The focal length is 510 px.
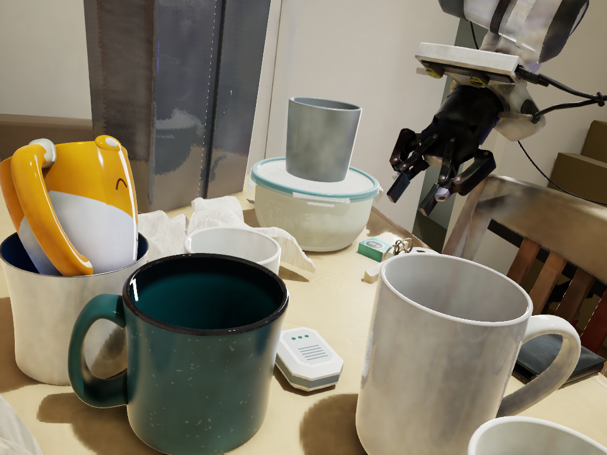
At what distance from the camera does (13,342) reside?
1.284 ft

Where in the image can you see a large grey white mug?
(426,342)

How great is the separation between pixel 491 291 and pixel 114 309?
0.237 m

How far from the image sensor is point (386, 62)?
216.4 centimetres

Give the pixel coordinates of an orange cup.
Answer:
(54, 189)

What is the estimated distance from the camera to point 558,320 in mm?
309

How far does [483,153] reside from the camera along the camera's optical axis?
0.631m

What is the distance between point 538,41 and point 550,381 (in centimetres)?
45.5

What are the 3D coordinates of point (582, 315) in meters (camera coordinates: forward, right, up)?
(2.031, 1.109, -0.349)

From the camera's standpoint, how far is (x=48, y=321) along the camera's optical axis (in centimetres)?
33.6

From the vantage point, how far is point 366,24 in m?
2.071

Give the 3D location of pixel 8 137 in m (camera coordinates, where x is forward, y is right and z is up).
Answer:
(1.321, -0.762, 0.233)

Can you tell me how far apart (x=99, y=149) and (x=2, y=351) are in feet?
0.568

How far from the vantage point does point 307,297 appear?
0.520 meters

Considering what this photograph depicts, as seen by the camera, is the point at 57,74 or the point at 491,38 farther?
the point at 57,74

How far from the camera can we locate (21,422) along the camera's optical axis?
258 millimetres

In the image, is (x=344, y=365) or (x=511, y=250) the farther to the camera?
(x=511, y=250)

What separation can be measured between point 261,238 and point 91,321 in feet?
0.564

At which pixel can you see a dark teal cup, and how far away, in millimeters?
[175, 349], 280 millimeters
